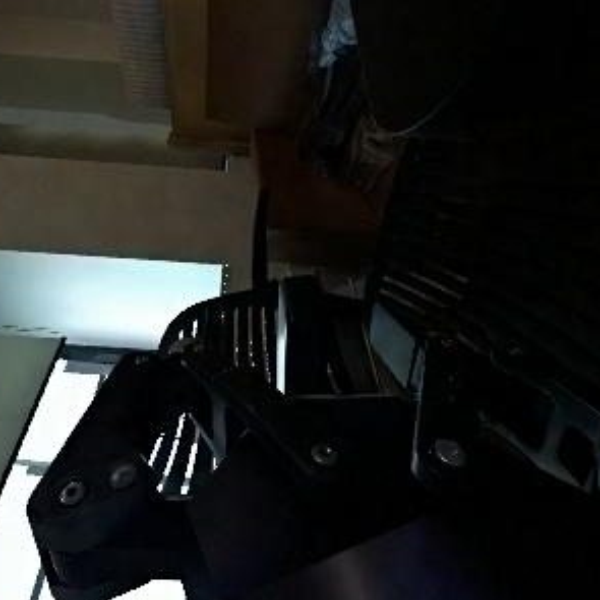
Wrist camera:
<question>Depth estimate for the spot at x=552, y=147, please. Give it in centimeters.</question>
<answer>38.2 cm</answer>
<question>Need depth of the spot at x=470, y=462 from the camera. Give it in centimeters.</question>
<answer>7.5 cm</answer>
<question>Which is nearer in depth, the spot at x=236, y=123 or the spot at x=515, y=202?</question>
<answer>The spot at x=515, y=202</answer>
